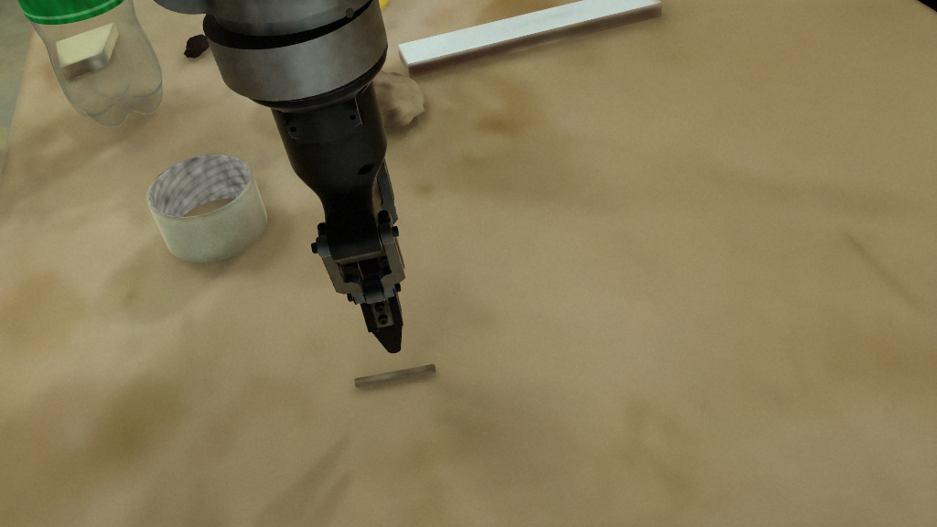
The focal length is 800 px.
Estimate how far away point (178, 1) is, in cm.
31.8
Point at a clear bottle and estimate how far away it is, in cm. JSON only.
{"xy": [124, 70], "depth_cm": 72.9}
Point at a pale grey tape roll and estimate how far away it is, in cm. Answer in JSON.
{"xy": [188, 186], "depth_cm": 65.2}
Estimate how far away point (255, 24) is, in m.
0.313
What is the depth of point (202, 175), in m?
0.653
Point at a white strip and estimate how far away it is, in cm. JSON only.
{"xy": [500, 38], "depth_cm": 79.9}
